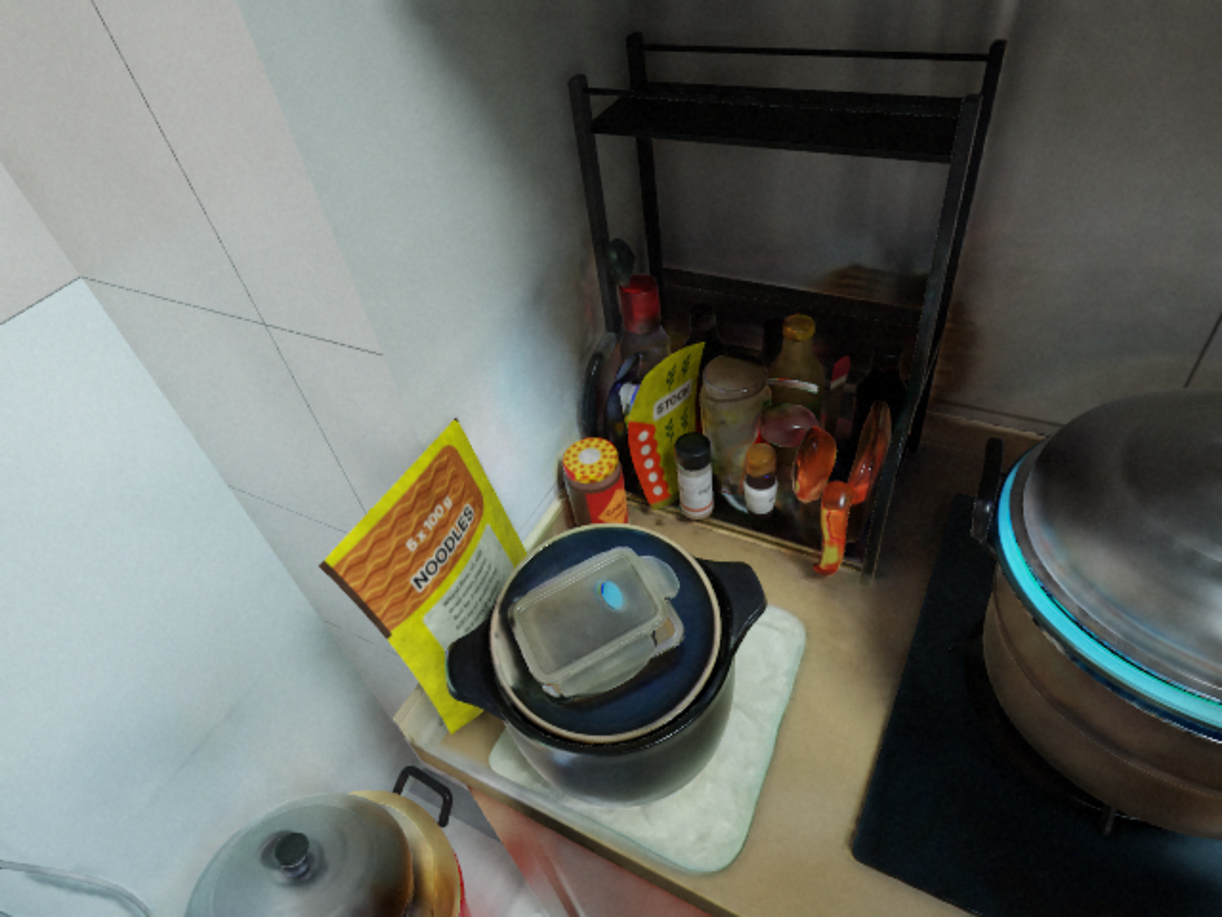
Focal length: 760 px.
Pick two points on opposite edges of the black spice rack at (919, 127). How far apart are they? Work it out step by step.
Actual size ~ 36.1 cm
Edge pixels: (591, 236), (947, 315)
Apparent size = sqrt((947 - 591)**2 + (315 - 236)**2) = 365 px
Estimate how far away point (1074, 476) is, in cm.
52.0
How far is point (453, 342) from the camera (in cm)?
66.5
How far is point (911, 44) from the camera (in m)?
0.680
